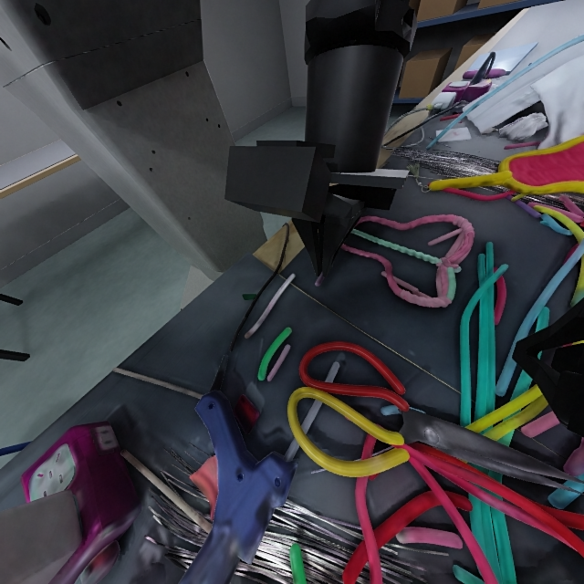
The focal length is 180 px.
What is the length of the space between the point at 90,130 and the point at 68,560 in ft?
1.24

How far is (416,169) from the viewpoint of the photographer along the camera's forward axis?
0.34m

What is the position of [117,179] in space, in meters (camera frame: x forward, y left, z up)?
(0.261, 0.259, 0.167)

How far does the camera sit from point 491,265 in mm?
214

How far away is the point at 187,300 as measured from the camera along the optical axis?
0.74 meters

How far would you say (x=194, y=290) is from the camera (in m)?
0.72

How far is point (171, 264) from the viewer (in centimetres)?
151.7

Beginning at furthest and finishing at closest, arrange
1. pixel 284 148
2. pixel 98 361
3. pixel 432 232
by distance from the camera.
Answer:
pixel 98 361 > pixel 432 232 > pixel 284 148

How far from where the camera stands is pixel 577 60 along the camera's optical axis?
0.29 m

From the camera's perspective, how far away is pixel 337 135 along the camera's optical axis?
111 mm

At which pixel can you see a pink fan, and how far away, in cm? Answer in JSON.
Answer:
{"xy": [559, 171], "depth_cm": 25.4}

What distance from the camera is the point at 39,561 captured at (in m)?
0.11

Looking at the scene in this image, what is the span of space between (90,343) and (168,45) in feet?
5.73

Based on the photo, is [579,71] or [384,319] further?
[579,71]

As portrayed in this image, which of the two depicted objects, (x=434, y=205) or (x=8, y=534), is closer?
(x=8, y=534)

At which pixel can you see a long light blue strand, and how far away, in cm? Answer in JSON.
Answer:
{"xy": [520, 74], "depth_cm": 31.0}

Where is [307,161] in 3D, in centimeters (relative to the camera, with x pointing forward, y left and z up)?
(6.5, -0.6, 4.8)

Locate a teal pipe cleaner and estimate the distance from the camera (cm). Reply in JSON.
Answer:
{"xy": [503, 548], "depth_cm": 11.5}

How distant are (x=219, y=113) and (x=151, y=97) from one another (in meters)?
0.10

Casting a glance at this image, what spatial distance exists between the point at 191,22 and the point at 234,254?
30.6 centimetres
